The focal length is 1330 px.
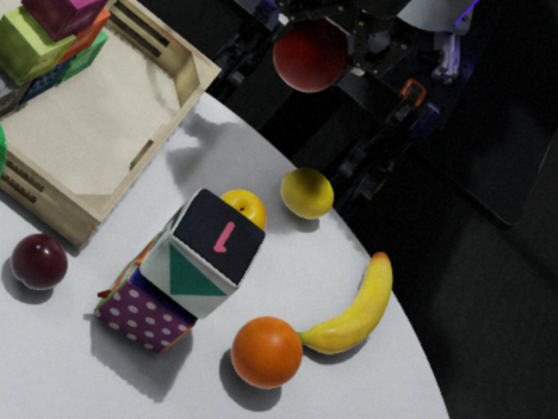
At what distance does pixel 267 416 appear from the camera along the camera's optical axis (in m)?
1.33

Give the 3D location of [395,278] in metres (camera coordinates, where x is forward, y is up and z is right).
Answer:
(2.597, -0.136, 0.228)

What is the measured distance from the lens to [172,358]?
1.31 metres

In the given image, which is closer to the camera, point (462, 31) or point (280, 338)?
point (280, 338)

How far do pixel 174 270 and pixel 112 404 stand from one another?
147 millimetres

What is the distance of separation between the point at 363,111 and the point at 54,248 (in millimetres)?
528

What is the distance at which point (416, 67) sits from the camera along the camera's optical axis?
1704mm

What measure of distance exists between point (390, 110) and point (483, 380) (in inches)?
41.82

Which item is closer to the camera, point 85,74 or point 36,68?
point 36,68

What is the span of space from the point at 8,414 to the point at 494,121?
831mm

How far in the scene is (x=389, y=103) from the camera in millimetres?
1658

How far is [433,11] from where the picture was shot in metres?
1.68

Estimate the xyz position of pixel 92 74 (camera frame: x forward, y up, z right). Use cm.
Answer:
(144.2, 14.6, -20.2)

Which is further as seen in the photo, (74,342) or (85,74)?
(85,74)

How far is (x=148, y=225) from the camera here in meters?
1.38

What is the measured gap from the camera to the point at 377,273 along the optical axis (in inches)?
57.66

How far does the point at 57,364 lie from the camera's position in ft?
4.05
